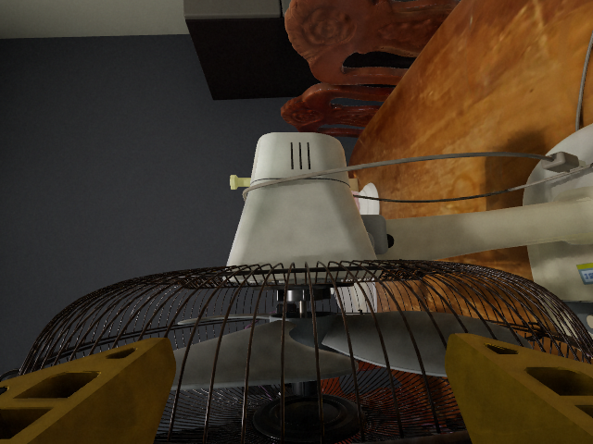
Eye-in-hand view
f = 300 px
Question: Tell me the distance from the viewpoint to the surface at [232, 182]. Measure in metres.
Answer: 0.306

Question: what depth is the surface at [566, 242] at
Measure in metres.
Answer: 0.351

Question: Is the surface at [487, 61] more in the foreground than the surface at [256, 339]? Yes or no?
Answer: no

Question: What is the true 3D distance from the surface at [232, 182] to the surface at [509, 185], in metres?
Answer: 0.452

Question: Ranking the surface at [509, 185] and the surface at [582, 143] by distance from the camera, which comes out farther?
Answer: surface at [509, 185]

